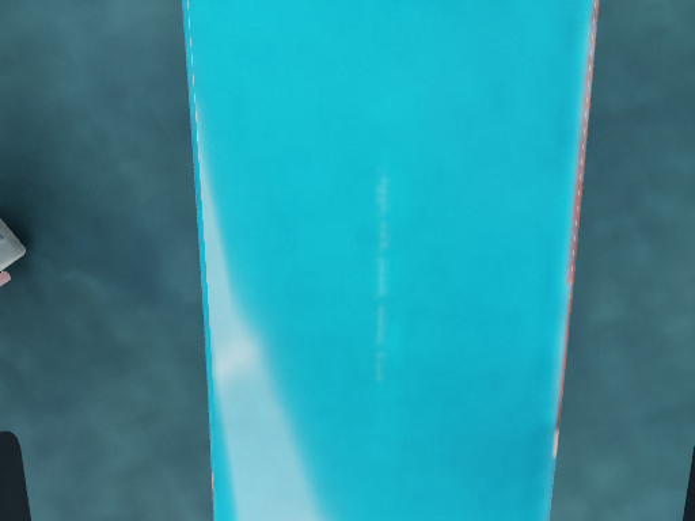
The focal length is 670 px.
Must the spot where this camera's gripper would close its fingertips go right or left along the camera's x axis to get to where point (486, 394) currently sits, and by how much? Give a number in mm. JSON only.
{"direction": "right", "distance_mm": 20}

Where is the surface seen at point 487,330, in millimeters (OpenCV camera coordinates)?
(21, 10, 98)

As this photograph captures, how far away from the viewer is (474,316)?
98 mm

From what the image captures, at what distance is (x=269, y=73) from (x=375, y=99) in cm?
1.5

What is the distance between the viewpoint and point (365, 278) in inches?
3.80

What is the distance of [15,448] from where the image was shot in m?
0.084

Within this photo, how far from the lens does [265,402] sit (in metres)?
0.102

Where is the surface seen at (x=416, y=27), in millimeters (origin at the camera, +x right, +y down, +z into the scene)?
(9, -31, 88)

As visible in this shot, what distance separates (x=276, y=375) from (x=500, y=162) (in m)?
0.045

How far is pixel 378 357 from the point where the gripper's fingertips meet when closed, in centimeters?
1.6

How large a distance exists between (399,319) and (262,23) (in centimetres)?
4.5

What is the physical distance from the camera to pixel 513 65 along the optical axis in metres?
0.089

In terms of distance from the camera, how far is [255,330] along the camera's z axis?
0.099 m

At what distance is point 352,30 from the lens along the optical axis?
0.088 metres

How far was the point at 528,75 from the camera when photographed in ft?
0.293

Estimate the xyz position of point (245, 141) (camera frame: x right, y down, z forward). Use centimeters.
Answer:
(-1.4, -1.6, 9.2)

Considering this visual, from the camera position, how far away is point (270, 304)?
9.8 centimetres

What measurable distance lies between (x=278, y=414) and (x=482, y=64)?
2.31 inches

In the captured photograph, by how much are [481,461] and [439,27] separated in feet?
0.211

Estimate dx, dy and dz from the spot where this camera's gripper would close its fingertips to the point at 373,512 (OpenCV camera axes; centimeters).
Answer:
(0.3, 1.1, 1.4)

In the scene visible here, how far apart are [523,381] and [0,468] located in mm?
71
